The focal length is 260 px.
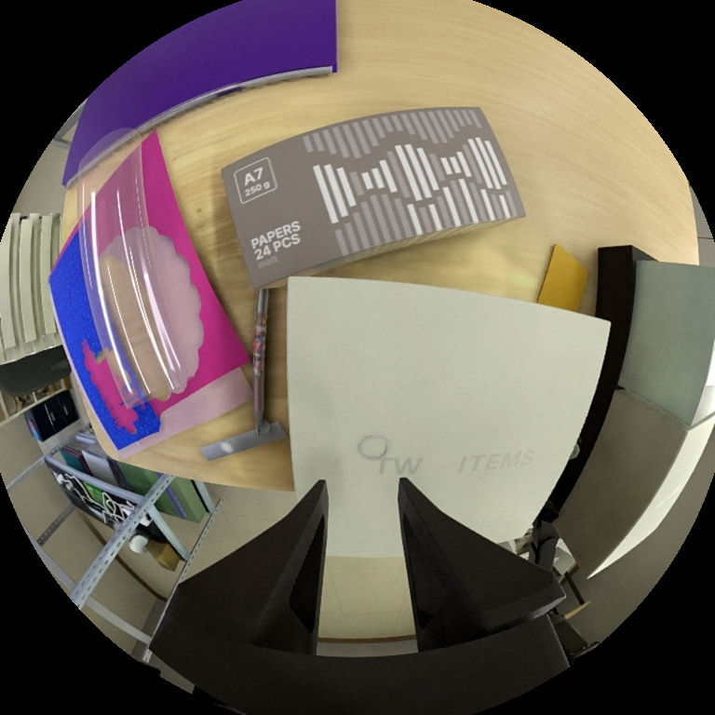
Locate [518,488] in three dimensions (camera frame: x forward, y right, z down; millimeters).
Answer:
(138, 110, 90)

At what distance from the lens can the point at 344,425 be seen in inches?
4.78

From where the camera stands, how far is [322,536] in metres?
0.08

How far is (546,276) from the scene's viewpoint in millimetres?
194

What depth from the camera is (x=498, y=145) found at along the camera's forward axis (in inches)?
4.66

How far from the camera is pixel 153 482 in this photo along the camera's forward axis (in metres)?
0.87

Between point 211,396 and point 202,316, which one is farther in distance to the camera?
point 211,396

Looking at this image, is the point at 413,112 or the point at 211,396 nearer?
the point at 413,112

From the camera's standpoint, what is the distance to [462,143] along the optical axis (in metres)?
0.12

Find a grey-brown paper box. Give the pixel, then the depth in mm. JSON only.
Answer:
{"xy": [333, 175], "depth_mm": 129}

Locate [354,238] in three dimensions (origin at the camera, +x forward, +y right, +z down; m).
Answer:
(0.141, -0.002, -0.070)

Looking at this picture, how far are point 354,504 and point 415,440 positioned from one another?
56 mm

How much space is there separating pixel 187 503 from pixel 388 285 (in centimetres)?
137.9

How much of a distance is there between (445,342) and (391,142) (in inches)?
5.10

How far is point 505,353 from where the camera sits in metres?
0.11

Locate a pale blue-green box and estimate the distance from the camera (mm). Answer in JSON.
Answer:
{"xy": [648, 347], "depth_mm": 130}

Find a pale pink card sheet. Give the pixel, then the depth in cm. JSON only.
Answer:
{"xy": [217, 392], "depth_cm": 22.8}

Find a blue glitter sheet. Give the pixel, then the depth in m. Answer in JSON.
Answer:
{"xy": [74, 316], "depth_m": 0.199}

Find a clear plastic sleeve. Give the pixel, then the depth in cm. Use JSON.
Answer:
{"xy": [135, 343], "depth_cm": 15.9}

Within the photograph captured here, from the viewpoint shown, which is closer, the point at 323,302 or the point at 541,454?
the point at 323,302

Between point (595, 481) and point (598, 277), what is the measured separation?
227mm

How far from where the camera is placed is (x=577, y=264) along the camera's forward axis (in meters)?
0.19
